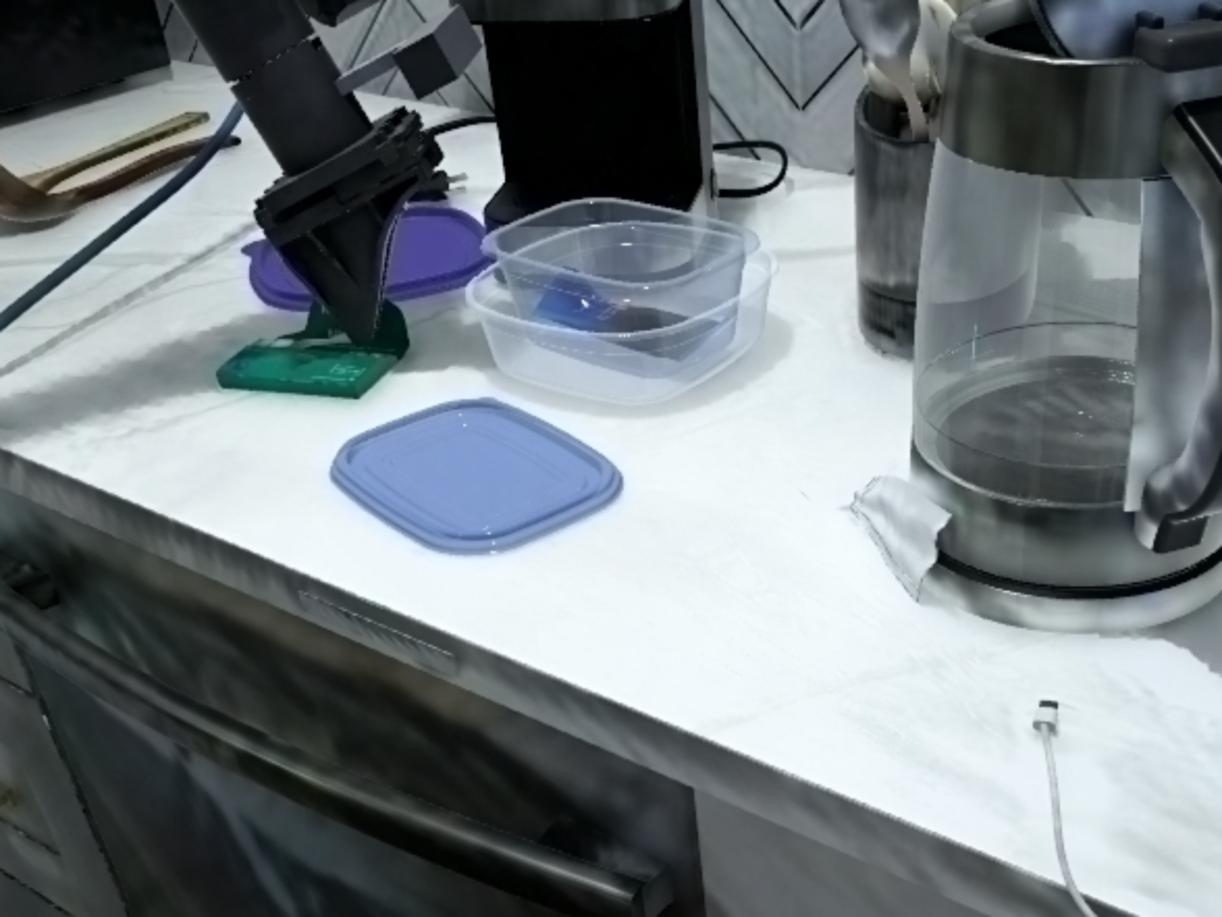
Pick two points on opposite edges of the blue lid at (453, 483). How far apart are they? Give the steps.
Real size ≈ 11.8 cm
Opposite edges: (368, 512), (581, 441)
Apparent size = √((581 − 368)² + (512 − 441)²) = 225 px
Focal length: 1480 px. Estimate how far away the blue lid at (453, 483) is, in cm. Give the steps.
Distance = focal length × real size ÷ apparent size = 1480 × 11.8 ÷ 225 = 77.6 cm
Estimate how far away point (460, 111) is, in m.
1.375
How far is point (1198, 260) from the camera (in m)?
0.560
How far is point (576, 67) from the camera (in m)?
1.033
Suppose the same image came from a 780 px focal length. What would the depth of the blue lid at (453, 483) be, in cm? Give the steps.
Distance = focal length × real size ÷ apparent size = 780 × 11.8 ÷ 225 = 40.9 cm
